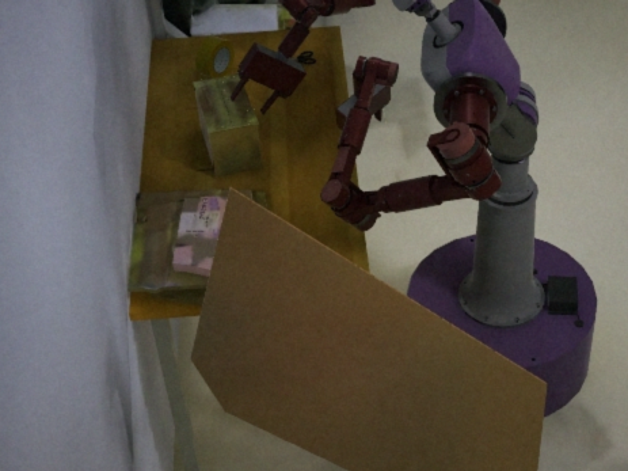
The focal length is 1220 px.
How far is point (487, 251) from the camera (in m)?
3.374
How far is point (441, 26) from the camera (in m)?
2.928
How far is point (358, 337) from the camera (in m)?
2.936
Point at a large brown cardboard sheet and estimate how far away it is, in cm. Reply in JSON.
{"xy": [327, 356], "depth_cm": 296.3}
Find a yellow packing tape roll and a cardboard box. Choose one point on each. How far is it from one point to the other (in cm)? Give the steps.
Yellow packing tape roll: pixel (214, 57), depth ≈ 362.2 cm
Cardboard box: pixel (231, 135), depth ≈ 327.9 cm
Difference across the image ≈ 28.1 cm
Depth difference = 362.2 − 327.9 = 34.3 cm
Distance = √(difference across the image² + depth difference²) = √(28.1² + 34.3²) = 44.3 cm
